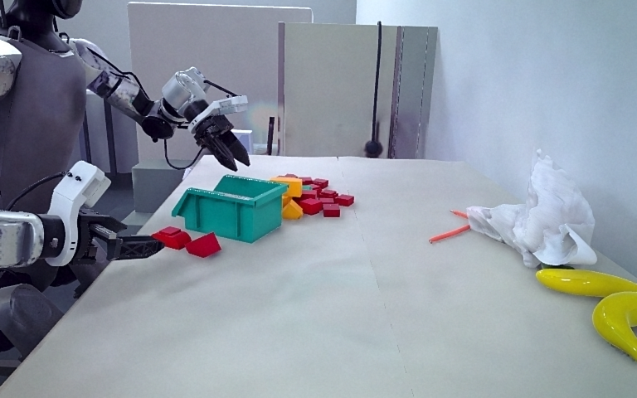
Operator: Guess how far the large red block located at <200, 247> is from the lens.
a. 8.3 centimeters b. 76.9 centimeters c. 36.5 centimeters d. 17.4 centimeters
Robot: b
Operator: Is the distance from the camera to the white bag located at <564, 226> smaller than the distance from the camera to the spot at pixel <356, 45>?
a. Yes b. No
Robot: a
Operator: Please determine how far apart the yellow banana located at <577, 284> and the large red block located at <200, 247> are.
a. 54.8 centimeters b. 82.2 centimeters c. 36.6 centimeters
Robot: a
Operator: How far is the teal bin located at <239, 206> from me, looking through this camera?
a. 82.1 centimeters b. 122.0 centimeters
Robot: a
